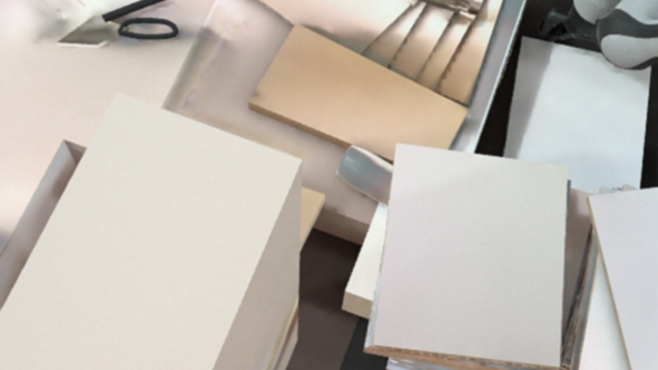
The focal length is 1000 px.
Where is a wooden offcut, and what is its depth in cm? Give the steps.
Pixel: (292, 95)
Endpoints: (338, 145), (379, 64)
Size in pixels = √((379 - 338)² + (145 - 64)²) = 91 px
Physical size ≈ 15.1 cm
Distance = focal length · physical size / size in pixels = 1000 · 15.1 / 91 = 165.9 cm
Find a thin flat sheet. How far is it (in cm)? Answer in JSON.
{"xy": [432, 22], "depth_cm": 165.6}
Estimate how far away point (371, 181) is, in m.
1.502
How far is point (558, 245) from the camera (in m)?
1.321
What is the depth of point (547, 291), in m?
1.296
